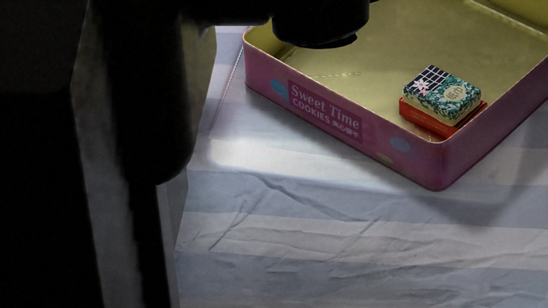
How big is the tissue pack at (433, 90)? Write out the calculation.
Physical size ≈ 7.6 cm
Edge pixels: (412, 79), (471, 111)
Size in the image = √((471 - 412)² + (111 - 79)²) = 67 px
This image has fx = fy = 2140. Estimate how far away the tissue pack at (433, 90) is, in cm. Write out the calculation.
Distance from the camera = focal length · physical size / size in the image = 2140 · 7.6 / 67 = 242.7 cm
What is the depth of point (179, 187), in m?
2.007
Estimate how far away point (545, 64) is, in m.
2.403
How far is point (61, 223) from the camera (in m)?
1.643
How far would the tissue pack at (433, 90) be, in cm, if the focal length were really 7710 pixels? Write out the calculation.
Distance from the camera = focal length · physical size / size in the image = 7710 · 7.6 / 67 = 874.6 cm
